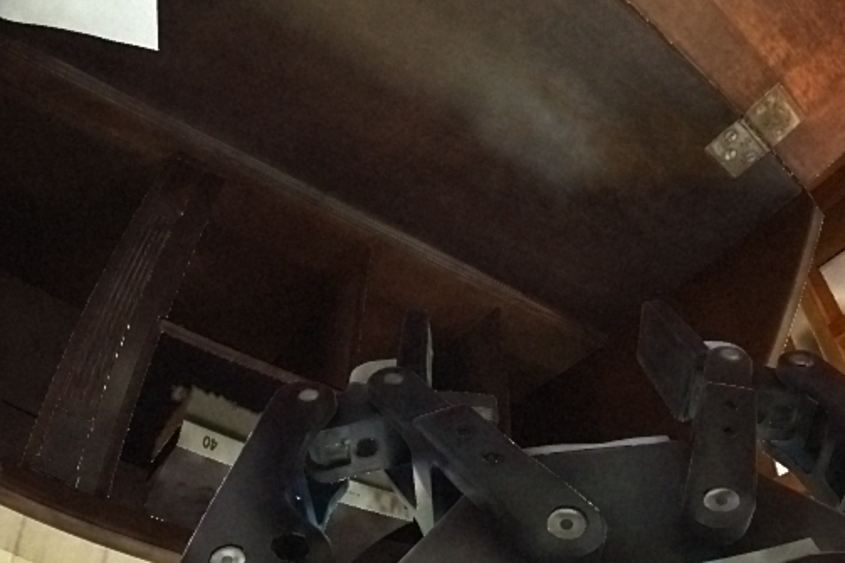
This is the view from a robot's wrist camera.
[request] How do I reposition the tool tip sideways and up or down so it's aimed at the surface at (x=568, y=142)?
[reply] Move the gripper 56 millimetres to the right and 37 millimetres up.
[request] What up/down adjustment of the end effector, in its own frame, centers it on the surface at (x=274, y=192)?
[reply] Around 3 millimetres up, I think.
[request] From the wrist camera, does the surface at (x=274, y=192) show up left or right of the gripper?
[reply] Left, as far as I can tell.
